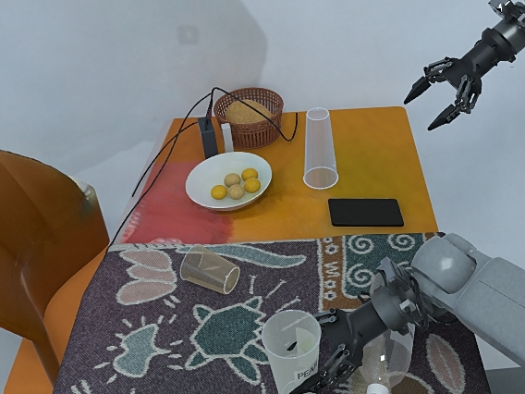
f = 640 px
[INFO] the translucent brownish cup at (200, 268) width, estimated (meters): 0.06
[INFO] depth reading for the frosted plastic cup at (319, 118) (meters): 1.34
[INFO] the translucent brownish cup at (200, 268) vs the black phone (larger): black phone
